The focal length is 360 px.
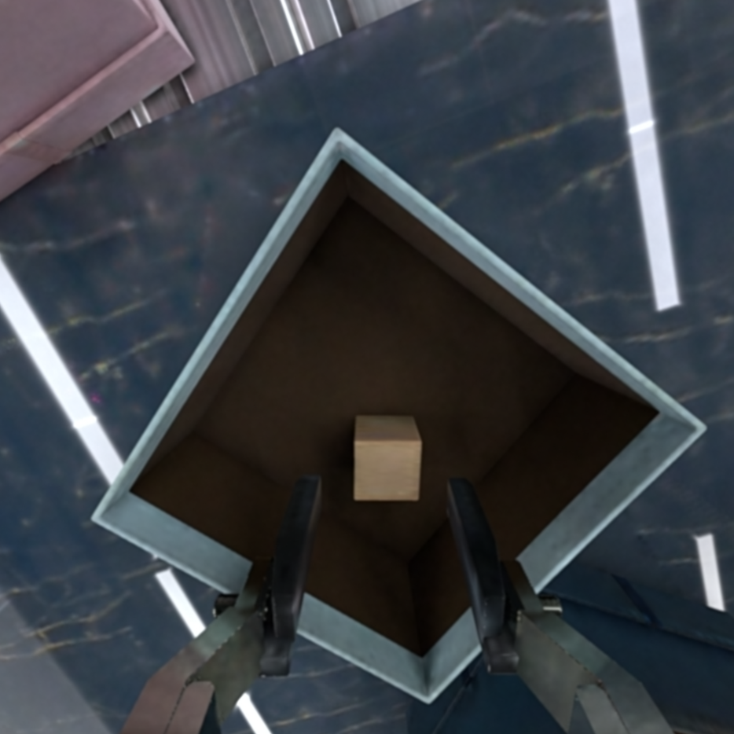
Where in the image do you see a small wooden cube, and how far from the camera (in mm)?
(381, 455), 162 mm

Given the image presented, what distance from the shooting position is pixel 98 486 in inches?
8.24

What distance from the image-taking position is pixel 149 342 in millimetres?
186

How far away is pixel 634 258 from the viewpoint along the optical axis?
0.572 ft

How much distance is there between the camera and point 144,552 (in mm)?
222

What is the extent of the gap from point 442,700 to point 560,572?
4.13 inches

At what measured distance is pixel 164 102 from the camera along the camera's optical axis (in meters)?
0.158

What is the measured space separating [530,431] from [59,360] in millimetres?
245

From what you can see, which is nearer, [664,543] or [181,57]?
[181,57]

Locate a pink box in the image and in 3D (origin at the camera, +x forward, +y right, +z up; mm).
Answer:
(90,106), at (140, -108, 102)

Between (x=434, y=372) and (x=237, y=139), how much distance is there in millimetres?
141

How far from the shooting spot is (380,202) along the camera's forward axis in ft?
0.423

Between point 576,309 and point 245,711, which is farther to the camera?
point 245,711

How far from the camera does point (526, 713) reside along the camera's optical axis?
16.6cm

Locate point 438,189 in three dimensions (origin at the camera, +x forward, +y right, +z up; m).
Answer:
(0.166, 0.033, 0.082)

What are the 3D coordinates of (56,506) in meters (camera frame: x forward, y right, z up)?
(0.213, -0.178, -0.080)

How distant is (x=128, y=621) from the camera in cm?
23.7

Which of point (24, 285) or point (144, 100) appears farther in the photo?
point (24, 285)

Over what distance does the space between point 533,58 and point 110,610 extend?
376 millimetres

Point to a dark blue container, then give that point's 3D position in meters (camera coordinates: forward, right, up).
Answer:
(642, 607), at (0.199, 0.148, -0.128)
